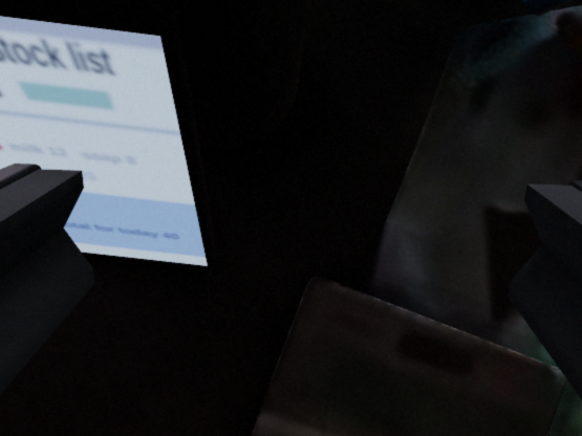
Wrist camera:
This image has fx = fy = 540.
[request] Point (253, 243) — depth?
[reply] 10.1 inches.
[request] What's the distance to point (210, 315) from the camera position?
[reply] 9.9 inches.
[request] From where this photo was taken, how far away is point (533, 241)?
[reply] 10.2 inches.
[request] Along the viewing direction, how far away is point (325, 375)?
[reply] 9.2 inches.
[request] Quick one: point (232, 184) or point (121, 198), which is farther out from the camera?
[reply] Point (232, 184).
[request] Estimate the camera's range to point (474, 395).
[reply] 9.1 inches.
